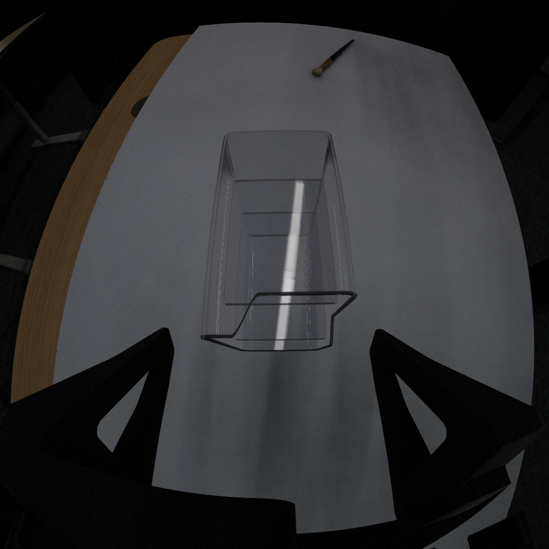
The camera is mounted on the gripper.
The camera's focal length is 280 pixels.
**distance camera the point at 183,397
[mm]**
205 mm

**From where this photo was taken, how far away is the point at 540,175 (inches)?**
41.3 in

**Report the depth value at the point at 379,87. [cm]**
30.8 cm

